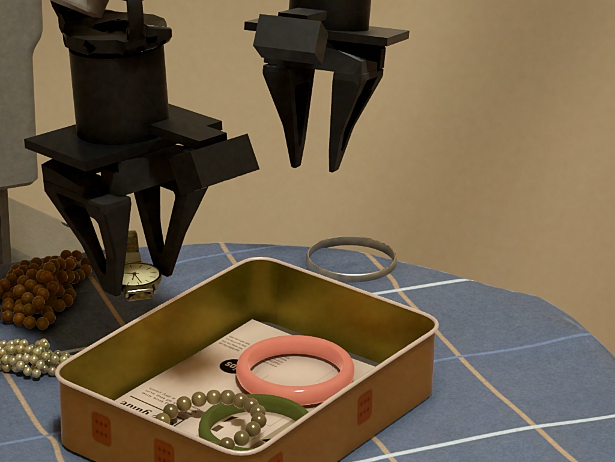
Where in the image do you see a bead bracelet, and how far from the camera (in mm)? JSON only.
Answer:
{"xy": [244, 402], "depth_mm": 1235}

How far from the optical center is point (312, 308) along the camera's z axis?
1351 mm

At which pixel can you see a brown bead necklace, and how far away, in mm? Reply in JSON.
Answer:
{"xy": [14, 287], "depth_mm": 1386}

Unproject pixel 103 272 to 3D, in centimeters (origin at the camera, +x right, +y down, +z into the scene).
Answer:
(-12.6, 2.5, 126.3)

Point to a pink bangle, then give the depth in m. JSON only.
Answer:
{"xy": [243, 369], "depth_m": 1.290}

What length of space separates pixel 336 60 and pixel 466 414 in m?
0.273

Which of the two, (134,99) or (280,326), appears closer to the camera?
(134,99)

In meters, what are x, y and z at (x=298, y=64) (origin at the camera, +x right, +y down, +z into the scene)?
(-0.006, -0.115, 1.405)

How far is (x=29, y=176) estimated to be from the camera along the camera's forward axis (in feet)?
5.466

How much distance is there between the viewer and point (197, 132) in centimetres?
118.7

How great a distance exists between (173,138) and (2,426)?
0.713ft

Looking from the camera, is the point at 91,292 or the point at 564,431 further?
the point at 91,292

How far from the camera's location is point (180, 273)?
144.6 centimetres

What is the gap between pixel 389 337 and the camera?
1.318 m

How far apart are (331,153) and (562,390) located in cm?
24.5

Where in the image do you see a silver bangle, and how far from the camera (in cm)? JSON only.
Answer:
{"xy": [381, 246], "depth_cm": 148.0}

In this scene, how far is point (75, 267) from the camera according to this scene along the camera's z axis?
1.450 metres

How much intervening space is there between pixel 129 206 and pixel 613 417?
0.330 m

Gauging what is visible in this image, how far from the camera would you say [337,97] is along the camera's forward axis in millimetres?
1406

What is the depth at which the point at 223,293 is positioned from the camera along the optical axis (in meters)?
1.346

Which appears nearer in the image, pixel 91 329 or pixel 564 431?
pixel 564 431

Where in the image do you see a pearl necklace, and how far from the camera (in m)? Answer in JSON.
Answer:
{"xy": [22, 357], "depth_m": 1.312}
